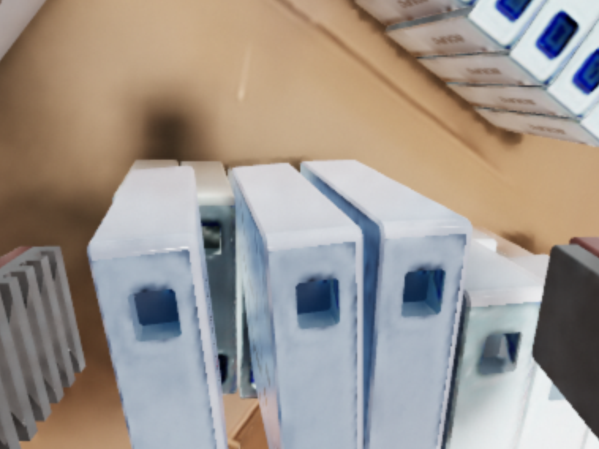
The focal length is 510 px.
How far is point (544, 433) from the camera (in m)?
0.14
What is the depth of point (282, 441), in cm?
12.3
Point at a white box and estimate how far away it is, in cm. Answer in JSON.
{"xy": [176, 407], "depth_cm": 11.3}
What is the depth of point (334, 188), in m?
0.14
